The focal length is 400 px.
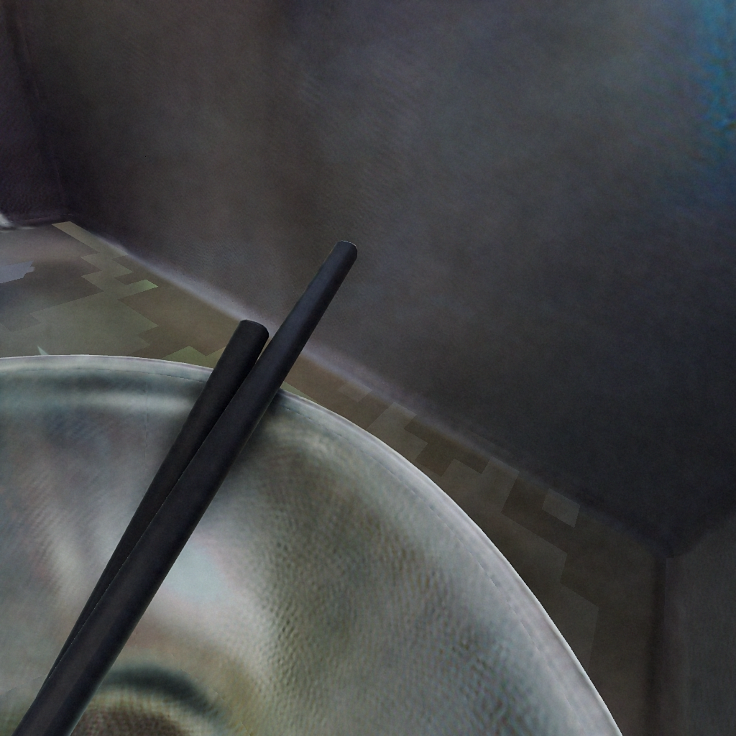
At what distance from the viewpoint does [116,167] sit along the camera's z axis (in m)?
0.322

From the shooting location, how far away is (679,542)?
18.5 centimetres

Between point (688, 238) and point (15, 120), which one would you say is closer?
point (688, 238)

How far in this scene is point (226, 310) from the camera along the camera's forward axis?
0.300m

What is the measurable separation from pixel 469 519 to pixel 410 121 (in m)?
0.175

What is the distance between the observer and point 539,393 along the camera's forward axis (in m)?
0.200

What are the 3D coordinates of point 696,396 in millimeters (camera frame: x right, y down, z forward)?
(134, 12, 164)

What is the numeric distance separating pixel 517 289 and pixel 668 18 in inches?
3.89

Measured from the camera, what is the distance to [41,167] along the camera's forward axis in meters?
0.359

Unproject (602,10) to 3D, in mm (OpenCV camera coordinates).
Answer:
(79, -121, 135)

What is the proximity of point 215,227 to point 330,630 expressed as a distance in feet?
0.869

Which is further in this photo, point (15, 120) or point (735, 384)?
point (15, 120)

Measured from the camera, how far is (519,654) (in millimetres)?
72

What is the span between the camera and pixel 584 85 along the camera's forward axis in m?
0.145

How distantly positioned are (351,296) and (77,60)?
0.282 metres

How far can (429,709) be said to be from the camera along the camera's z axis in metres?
0.082

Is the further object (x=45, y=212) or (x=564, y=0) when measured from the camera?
(x=45, y=212)
